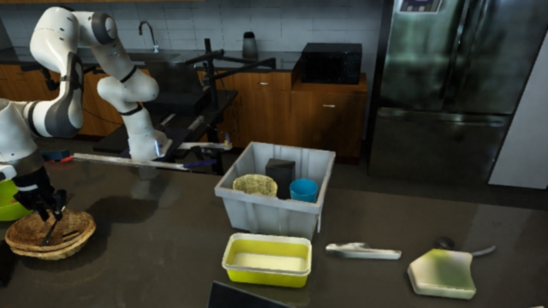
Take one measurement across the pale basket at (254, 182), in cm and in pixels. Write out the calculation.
True size ≈ 14.0 cm
Edges: (233, 182), (277, 186)
Apparent size = √((277 - 233)² + (186 - 182)²) = 44 px
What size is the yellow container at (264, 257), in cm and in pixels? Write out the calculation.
True size ≈ 22.5 cm
Edges: (223, 255), (310, 263)
Apparent size = √((310 - 223)² + (263 - 255)²) = 87 px
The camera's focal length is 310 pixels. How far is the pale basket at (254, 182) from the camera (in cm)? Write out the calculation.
Depth = focal length · true size / apparent size = 310 · 14.0 / 44 = 98.6 cm
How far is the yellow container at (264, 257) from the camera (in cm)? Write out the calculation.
Depth = focal length · true size / apparent size = 310 · 22.5 / 87 = 80.2 cm
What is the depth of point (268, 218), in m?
0.899
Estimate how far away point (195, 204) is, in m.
1.089
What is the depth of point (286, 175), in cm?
100.3
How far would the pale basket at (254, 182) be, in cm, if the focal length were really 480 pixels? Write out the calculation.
Depth = focal length · true size / apparent size = 480 · 14.0 / 44 = 152.7 cm
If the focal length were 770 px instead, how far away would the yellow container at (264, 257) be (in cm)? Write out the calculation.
Depth = focal length · true size / apparent size = 770 · 22.5 / 87 = 199.1 cm
